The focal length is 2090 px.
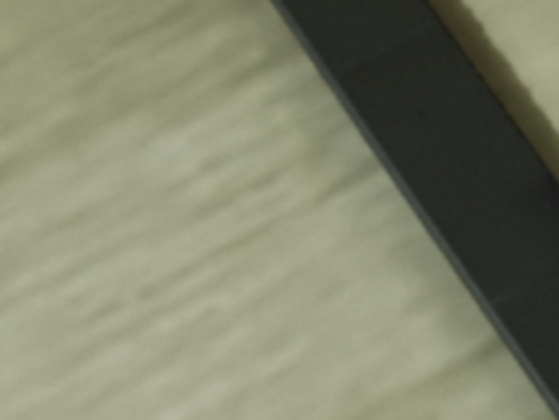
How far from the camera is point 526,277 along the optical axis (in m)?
0.249

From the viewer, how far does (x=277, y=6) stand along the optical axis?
0.270 metres

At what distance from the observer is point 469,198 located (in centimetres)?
25.5

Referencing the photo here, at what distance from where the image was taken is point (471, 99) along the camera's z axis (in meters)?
0.261

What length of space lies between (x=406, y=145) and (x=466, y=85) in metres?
0.012

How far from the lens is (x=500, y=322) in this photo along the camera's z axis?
0.809 ft

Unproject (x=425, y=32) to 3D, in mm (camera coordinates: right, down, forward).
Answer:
(19, -23, 266)

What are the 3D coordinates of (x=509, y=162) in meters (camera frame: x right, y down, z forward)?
(0.028, -0.006, 0.257)

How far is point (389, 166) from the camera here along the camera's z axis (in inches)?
10.13

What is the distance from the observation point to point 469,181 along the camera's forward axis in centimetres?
25.6

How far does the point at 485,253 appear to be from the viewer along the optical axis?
251 mm

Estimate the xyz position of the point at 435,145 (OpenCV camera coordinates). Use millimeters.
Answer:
(19, -8, 258)

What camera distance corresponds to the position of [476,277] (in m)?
0.249
